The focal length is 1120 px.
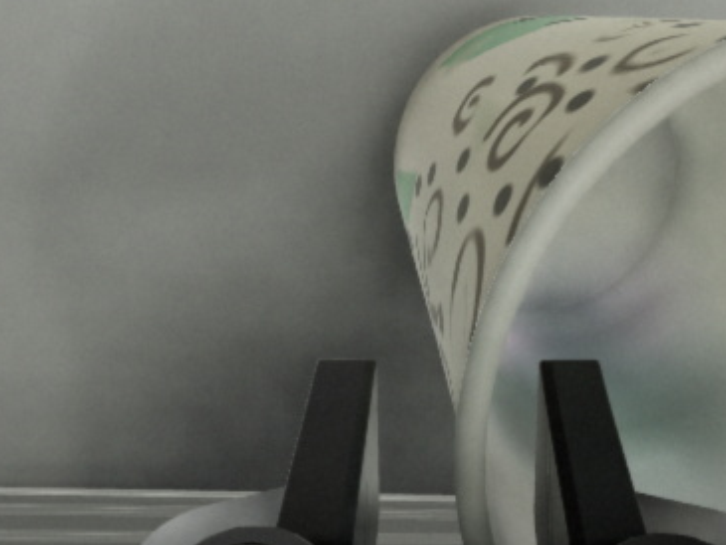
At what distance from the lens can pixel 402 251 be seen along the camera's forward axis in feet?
0.738

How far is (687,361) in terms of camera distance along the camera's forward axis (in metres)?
0.198

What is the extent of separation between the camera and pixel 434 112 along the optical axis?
18.2 cm

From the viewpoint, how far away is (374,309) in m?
0.229

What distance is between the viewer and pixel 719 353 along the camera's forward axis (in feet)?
0.637

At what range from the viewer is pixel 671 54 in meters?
0.115

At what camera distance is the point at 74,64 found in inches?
8.03

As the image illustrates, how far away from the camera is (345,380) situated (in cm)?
12.3
